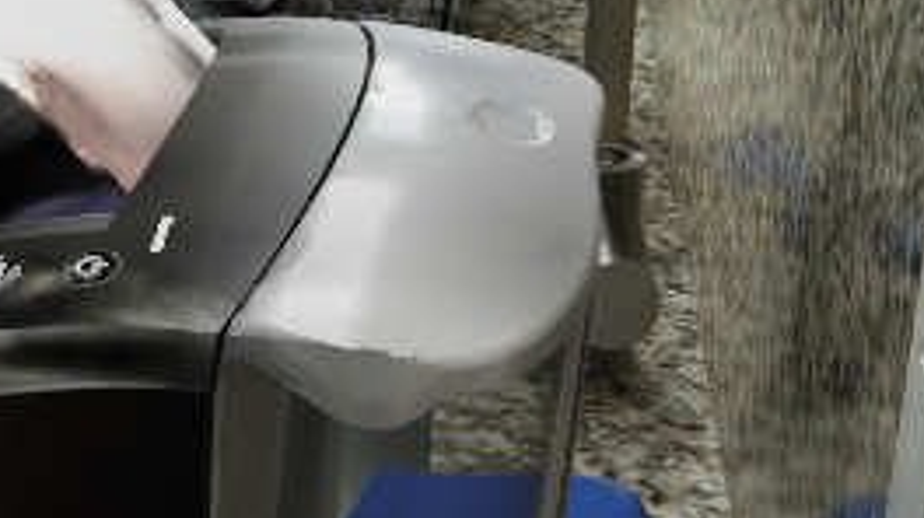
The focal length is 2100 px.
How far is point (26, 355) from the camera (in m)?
0.395
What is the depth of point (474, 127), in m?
0.478
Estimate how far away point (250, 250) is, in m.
0.417
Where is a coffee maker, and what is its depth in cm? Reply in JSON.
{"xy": [362, 474], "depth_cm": 40.2}
